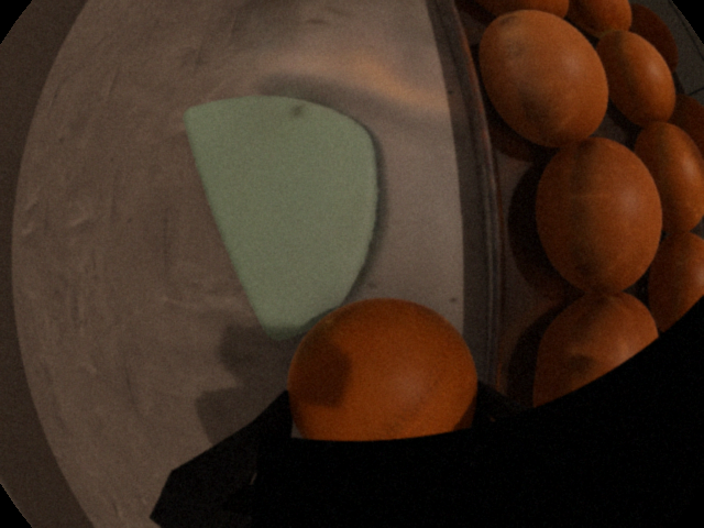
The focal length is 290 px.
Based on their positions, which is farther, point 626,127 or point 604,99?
point 626,127

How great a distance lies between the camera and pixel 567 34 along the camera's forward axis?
0.091 meters

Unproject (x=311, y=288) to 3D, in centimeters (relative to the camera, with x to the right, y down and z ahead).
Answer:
(-2.2, 1.4, 15.7)

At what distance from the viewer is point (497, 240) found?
136 millimetres

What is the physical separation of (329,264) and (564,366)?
145 mm

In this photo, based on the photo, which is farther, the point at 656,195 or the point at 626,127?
the point at 626,127

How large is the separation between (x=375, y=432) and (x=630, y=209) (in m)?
0.159

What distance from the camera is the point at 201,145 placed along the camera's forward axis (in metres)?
0.156

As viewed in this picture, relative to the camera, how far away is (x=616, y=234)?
99 millimetres

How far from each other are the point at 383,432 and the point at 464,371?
0.141 ft

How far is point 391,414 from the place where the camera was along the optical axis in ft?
0.314

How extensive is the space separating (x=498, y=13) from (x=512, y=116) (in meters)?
0.116

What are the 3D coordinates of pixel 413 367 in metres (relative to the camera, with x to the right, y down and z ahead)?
(0.023, 0.039, 0.101)

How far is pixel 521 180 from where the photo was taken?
0.157 m

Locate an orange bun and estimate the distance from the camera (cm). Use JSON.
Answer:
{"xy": [531, 97], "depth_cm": 11.5}

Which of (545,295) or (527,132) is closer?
(527,132)

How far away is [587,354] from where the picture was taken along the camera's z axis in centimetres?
10.9

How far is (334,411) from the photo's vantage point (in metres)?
0.100

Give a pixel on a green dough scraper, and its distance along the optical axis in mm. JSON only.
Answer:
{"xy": [286, 161], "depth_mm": 156}
